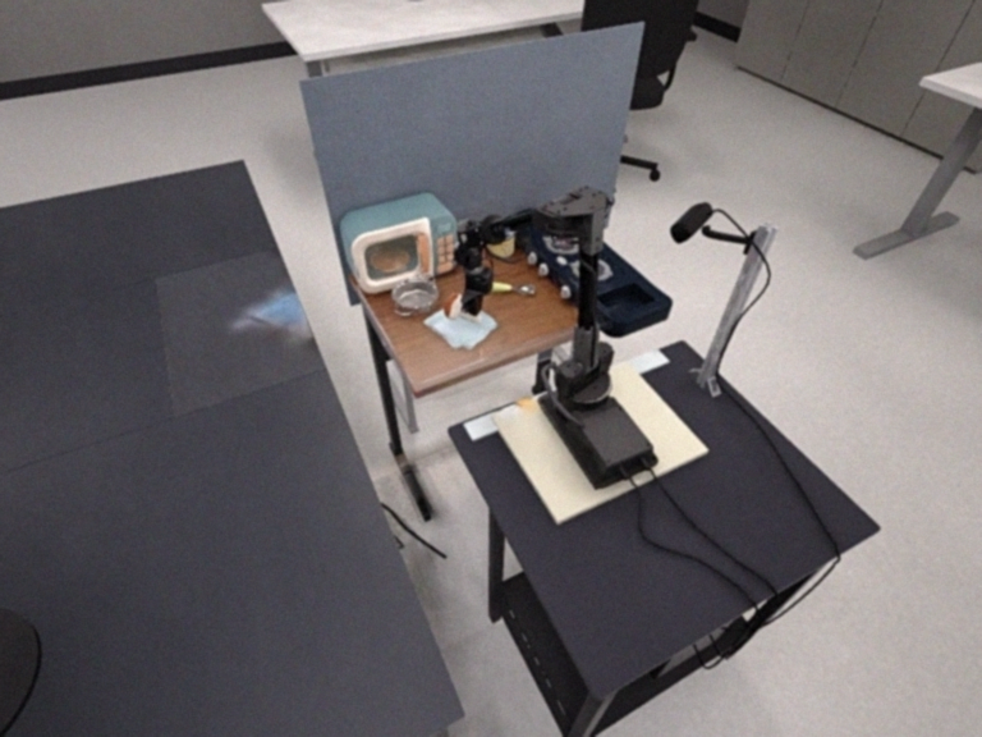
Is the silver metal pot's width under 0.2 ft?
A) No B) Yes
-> A
